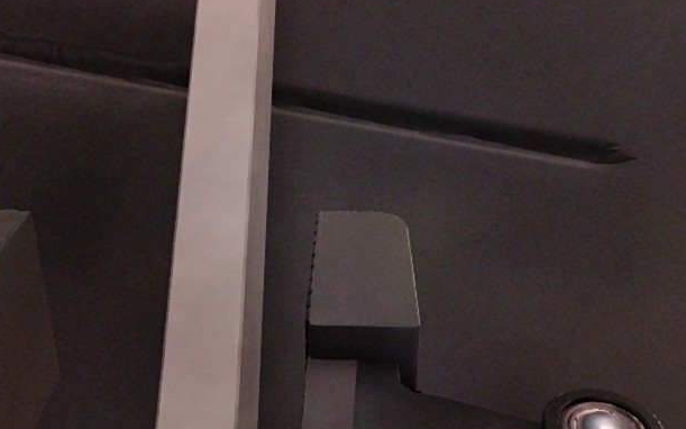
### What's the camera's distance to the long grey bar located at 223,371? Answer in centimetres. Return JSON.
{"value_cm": 8.7}

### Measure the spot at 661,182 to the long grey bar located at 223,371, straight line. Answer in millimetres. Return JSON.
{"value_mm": 143}

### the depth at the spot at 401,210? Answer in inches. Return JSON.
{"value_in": 7.7}

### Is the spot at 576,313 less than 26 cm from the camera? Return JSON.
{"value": true}

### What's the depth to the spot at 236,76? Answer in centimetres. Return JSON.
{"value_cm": 10.4}

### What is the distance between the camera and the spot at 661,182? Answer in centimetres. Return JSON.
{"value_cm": 19.9}

